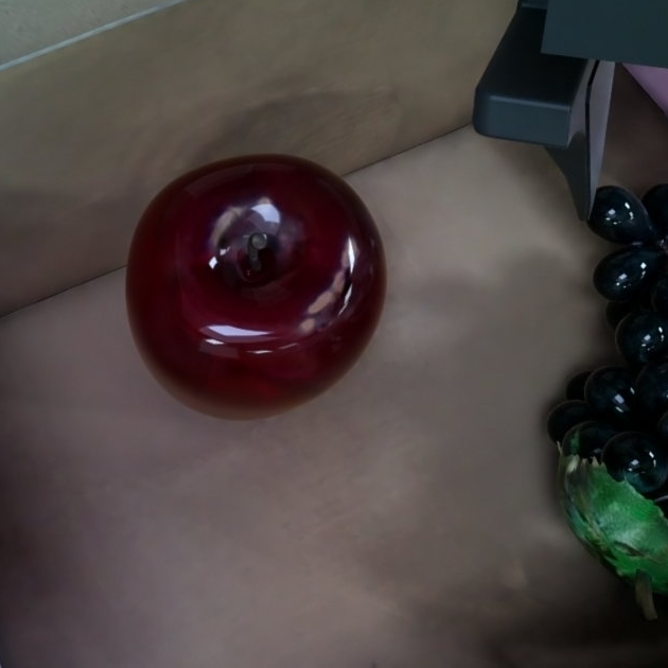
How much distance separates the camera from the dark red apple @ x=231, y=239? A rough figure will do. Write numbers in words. twelve inches
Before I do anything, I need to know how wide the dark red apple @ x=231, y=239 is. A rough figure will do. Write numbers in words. three inches
